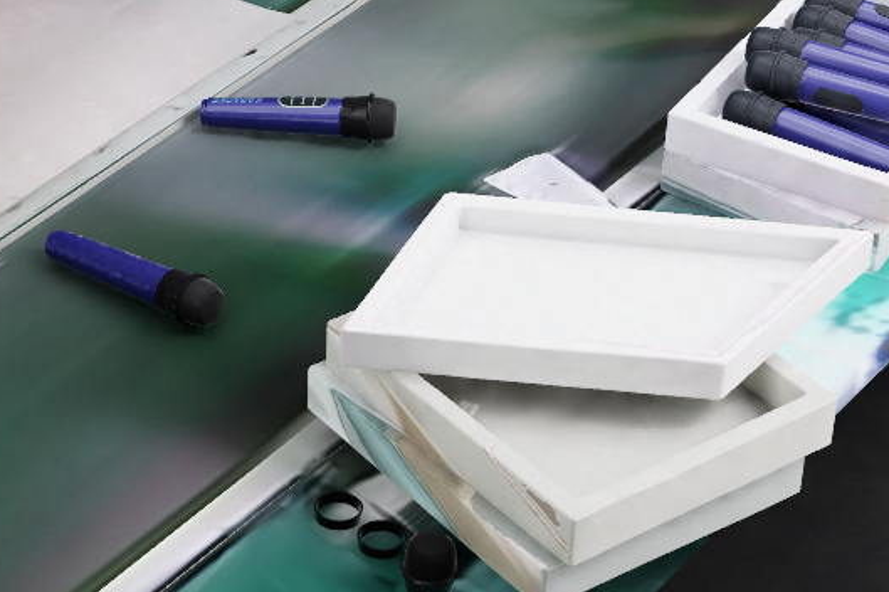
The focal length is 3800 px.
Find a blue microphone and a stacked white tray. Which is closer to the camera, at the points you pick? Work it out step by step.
Blue microphone: at (370, 116), depth ≈ 385.4 cm
Stacked white tray: at (525, 308), depth ≈ 338.1 cm
Depths: 338.1 < 385.4
Closer to the camera: stacked white tray
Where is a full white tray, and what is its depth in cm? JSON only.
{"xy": [841, 125], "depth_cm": 379.6}
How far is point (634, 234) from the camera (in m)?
3.46
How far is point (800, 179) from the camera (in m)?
3.74
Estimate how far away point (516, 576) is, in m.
3.23
